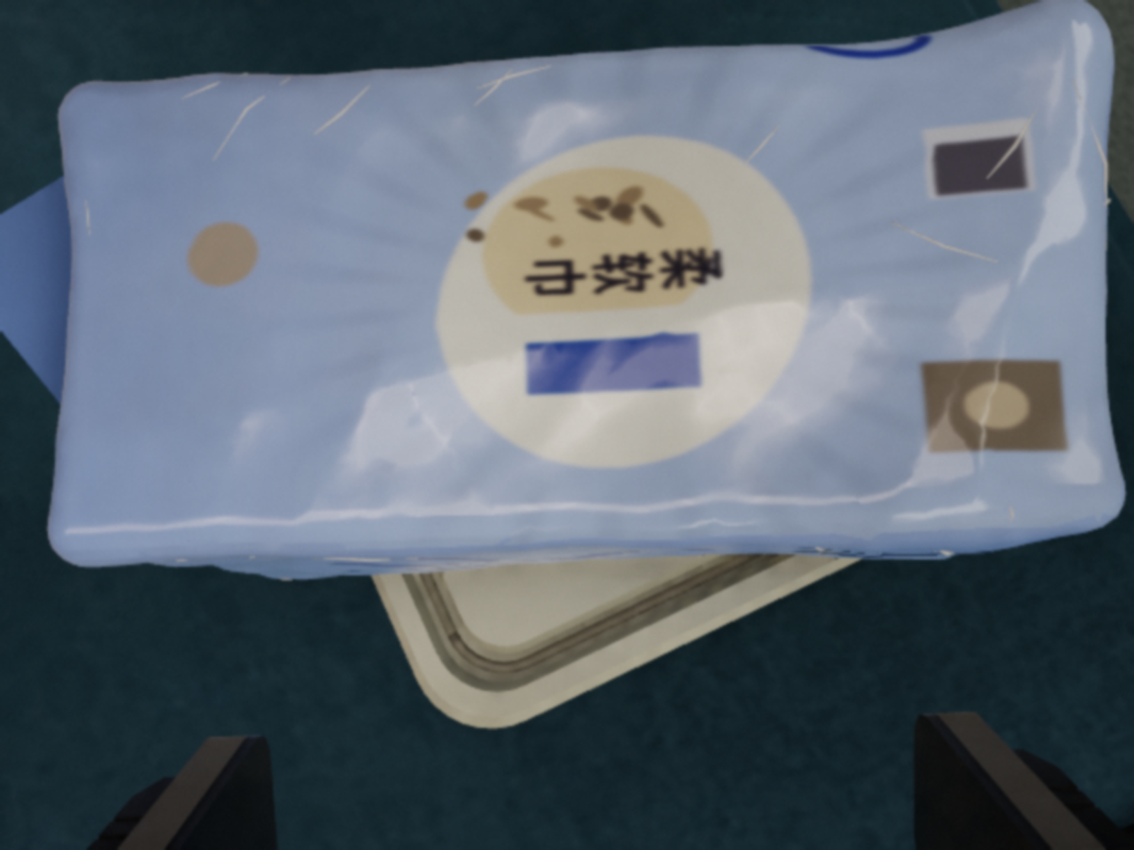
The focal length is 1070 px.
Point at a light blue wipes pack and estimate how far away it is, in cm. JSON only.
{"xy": [624, 340], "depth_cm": 19.1}
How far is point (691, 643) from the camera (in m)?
0.382
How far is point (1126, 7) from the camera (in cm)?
113.4
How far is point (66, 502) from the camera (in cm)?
19.6
